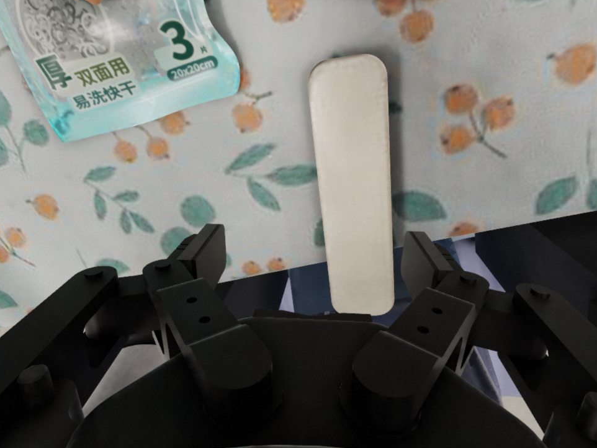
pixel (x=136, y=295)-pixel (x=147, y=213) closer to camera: Pixel (x=136, y=295)
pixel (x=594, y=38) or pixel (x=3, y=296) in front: Pixel (x=594, y=38)
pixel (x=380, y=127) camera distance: 22.6 cm
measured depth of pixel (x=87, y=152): 28.9 cm
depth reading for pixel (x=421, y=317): 7.8 cm
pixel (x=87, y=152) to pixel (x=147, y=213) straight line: 6.9 cm
